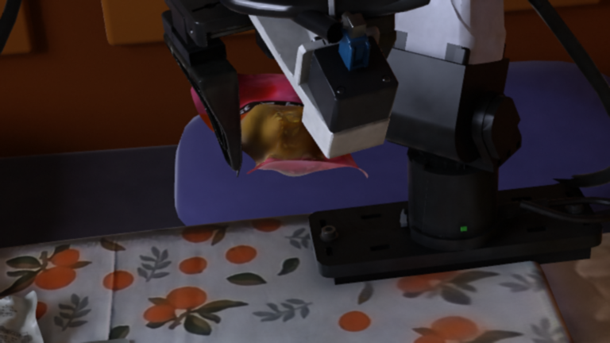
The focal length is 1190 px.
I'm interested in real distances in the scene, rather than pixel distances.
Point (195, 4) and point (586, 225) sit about 383mm from each other.
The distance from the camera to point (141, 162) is 1540mm.
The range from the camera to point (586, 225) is 835mm.
